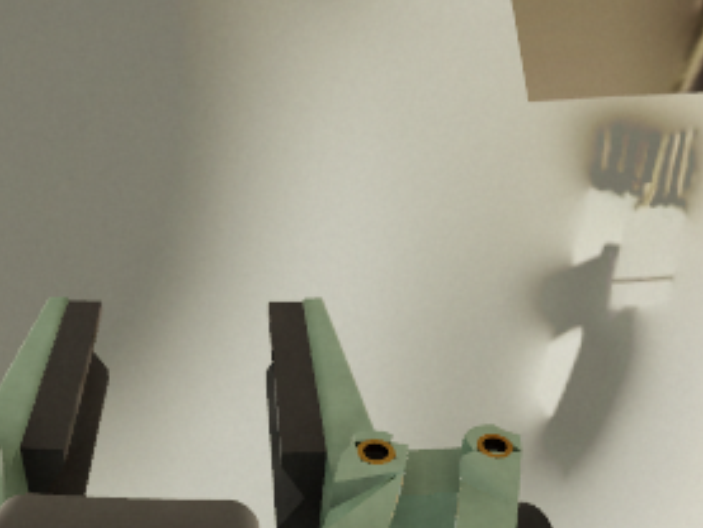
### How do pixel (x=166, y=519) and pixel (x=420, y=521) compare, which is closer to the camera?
pixel (x=166, y=519)

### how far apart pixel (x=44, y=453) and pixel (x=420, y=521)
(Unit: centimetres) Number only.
6.3

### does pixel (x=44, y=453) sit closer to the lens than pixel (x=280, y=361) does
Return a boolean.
true

